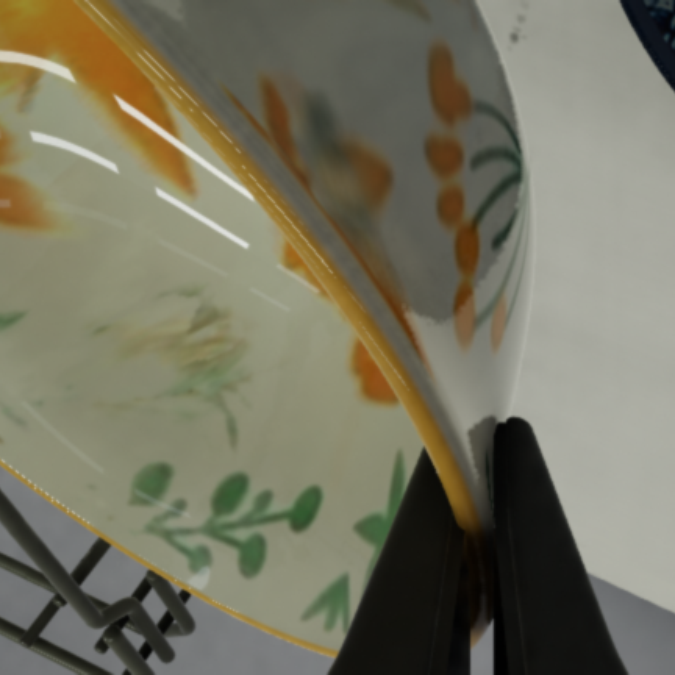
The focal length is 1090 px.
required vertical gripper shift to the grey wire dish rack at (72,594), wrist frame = Down by 0.137 metres.
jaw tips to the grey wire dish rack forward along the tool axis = 0.138 metres.
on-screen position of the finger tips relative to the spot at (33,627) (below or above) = Above.
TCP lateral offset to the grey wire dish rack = Left by 0.107 metres.
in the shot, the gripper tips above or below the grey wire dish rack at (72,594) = Above.
